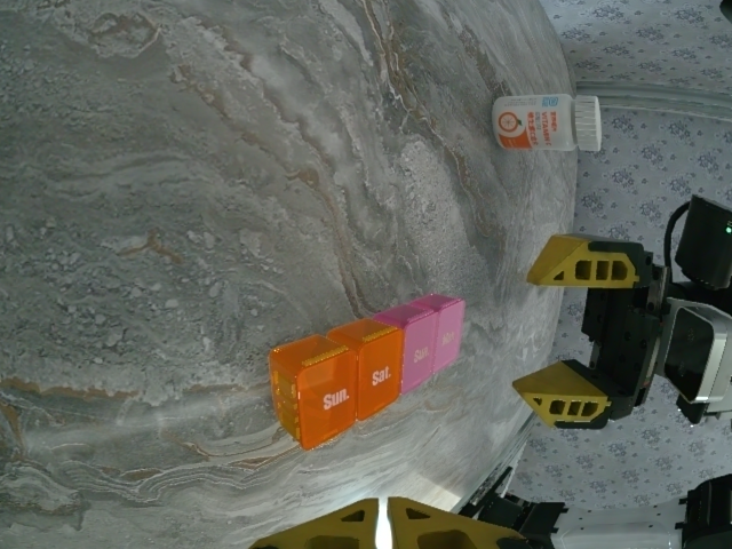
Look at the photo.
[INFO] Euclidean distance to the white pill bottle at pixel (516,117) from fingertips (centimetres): 25
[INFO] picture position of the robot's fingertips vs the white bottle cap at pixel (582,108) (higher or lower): lower
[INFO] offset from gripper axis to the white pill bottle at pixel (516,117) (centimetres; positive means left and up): (-10, 15)
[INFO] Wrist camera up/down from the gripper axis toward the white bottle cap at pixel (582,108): up
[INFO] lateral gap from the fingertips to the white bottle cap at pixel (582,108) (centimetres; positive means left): -14
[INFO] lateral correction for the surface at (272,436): left
